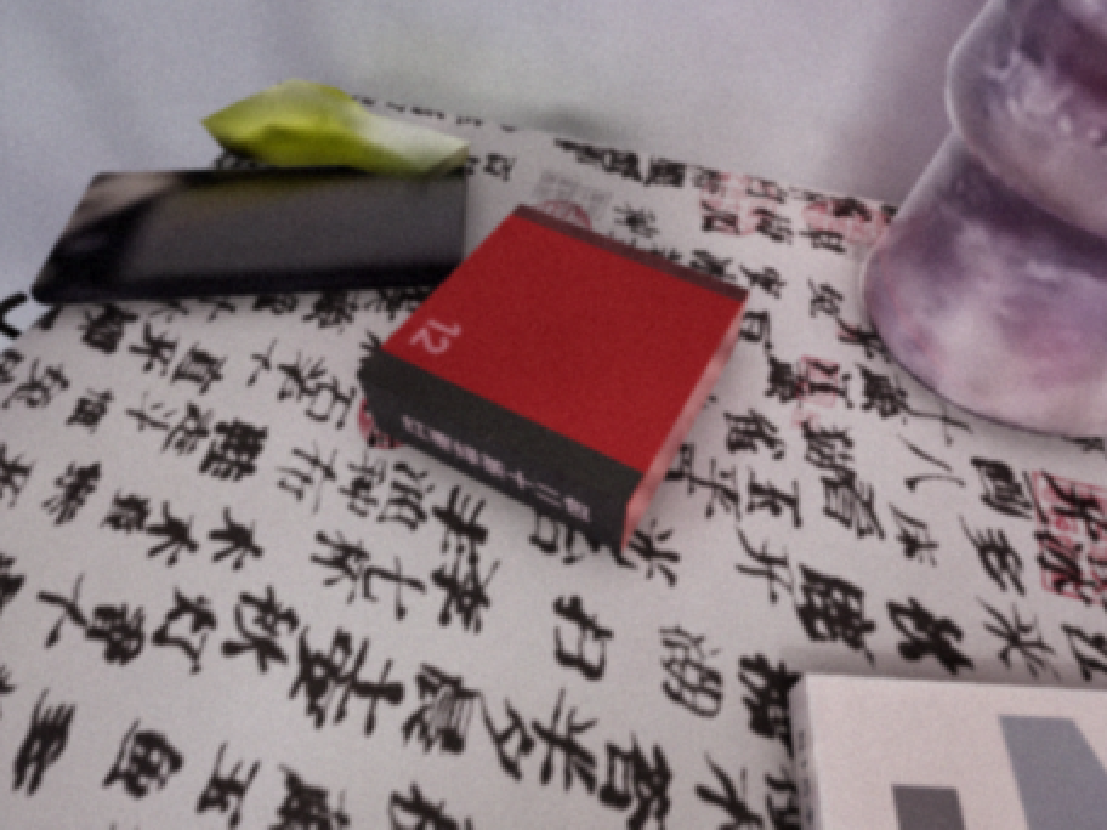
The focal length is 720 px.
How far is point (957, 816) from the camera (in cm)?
17.1
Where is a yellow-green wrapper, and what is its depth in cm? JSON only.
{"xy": [418, 156], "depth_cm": 32.5}
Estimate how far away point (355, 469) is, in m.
0.247
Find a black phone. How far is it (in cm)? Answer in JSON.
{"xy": [146, 222], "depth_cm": 30.8}
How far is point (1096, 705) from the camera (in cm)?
18.8
